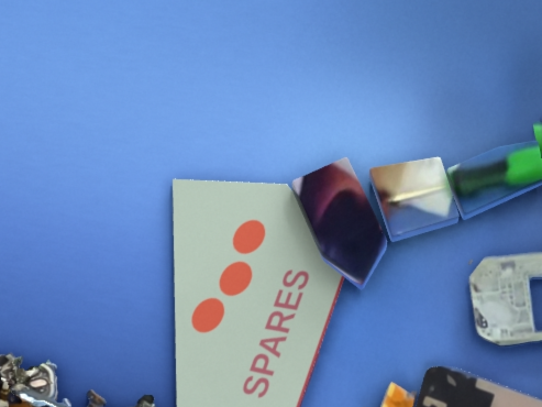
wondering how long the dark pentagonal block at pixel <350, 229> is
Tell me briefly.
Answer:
Best guess, 73 mm.
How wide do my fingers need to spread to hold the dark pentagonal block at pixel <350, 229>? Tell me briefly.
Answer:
Probably around 38 mm.
